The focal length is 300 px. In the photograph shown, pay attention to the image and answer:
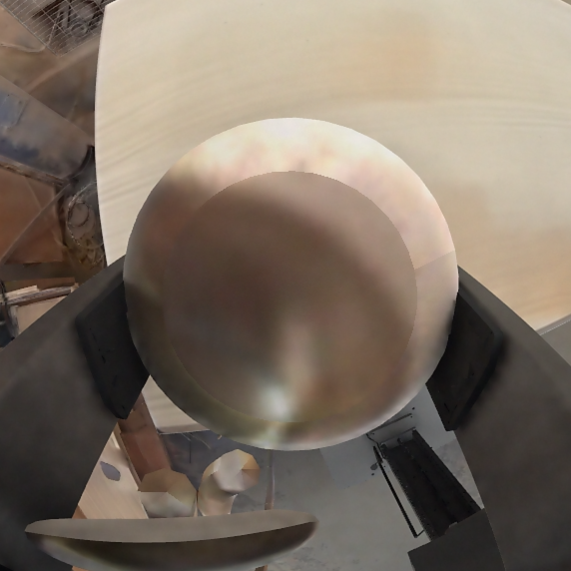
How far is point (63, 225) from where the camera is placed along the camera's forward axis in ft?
3.82

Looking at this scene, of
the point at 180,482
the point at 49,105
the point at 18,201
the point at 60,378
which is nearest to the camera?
the point at 60,378

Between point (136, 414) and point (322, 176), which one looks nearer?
point (322, 176)

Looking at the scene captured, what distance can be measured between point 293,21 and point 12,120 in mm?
1089

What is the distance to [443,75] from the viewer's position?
0.471ft

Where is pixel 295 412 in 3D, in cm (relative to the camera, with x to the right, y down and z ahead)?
(0.2, 2.1, 4.6)

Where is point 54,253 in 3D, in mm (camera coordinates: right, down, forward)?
(-1056, -145, 1074)

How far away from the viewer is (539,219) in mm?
150

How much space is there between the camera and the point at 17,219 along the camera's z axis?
0.86 metres

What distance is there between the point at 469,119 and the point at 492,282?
10.7cm

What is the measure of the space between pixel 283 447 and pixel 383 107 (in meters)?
0.18

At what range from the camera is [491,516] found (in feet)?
0.10

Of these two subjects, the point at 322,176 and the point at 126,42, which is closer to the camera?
the point at 322,176

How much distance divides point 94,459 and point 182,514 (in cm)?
5.9

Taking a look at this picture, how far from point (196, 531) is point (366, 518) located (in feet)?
6.30

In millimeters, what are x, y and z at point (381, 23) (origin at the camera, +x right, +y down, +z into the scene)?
(64, -180, 141)

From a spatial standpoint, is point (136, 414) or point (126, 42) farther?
point (136, 414)

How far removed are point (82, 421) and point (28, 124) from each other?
1243mm

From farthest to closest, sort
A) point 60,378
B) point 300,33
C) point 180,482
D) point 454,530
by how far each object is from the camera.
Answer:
point 454,530, point 300,33, point 180,482, point 60,378

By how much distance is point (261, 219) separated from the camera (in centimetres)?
4.2

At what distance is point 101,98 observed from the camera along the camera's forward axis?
0.15m

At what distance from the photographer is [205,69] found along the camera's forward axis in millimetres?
149

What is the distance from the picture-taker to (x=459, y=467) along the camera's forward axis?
130.8 cm
